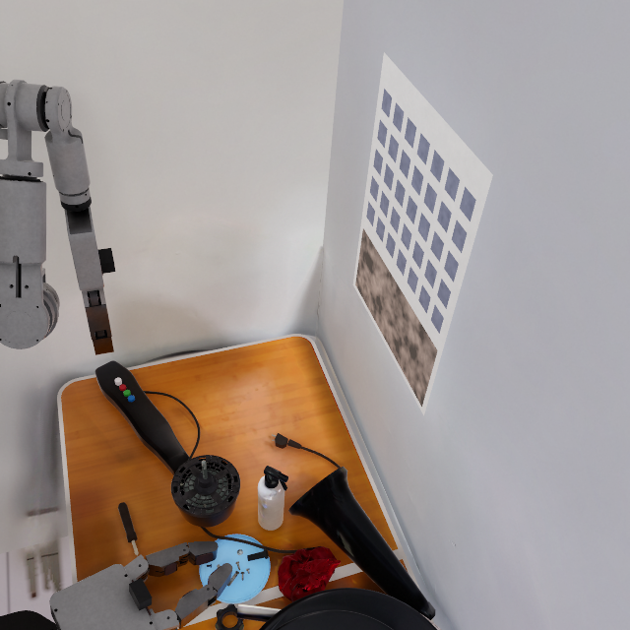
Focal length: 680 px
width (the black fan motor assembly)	0.4 ft.
